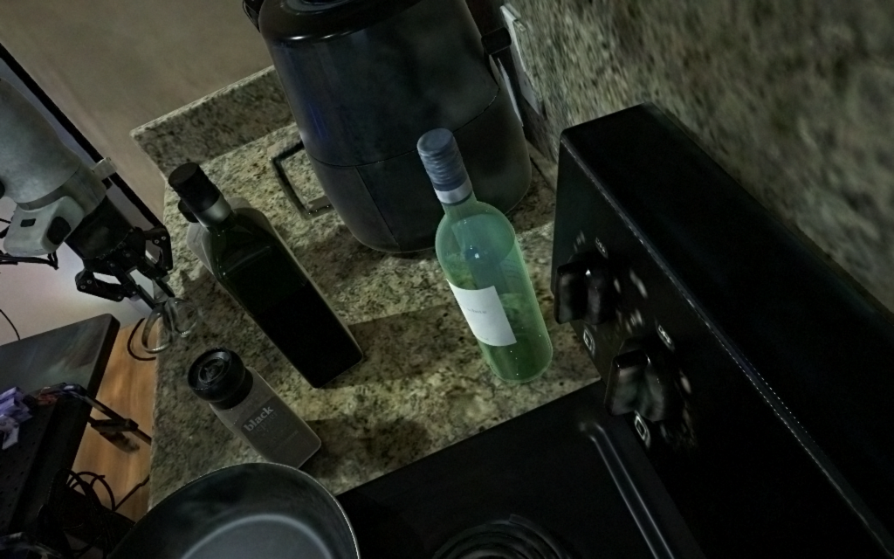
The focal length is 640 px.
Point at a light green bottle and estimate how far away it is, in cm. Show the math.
Pixel: (492, 315)
Opposite edges: (441, 268), (518, 243)
Span in the image = √((518 − 441)² + (268 − 243)²) = 81 px
Real span ≈ 7.2 cm
Depth = focal length × real span ÷ span in the image = 640 × 7.2 ÷ 81 = 56.9 cm
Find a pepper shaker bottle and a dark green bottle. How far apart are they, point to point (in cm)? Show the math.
Pepper shaker bottle: pixel (257, 427), depth ≈ 63.8 cm
Dark green bottle: pixel (230, 237), depth ≈ 61.5 cm
Offset across the image ≈ 19.0 cm
Depth offset = 63.8 − 61.5 = 2.3 cm
Distance = √(offset across the image² + depth offset²) = √(19.0² + 2.3²) = 19.1 cm
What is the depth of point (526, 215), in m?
0.855
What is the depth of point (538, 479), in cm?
56.8
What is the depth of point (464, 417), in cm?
68.5
